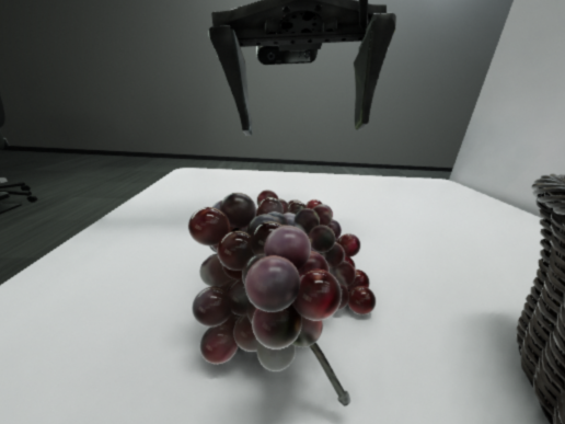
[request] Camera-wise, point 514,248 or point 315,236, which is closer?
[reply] Point 315,236
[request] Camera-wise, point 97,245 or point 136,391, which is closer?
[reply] Point 136,391
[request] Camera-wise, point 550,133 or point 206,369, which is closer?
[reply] Point 206,369
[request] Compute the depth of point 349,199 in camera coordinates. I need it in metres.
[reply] About 0.363 meters
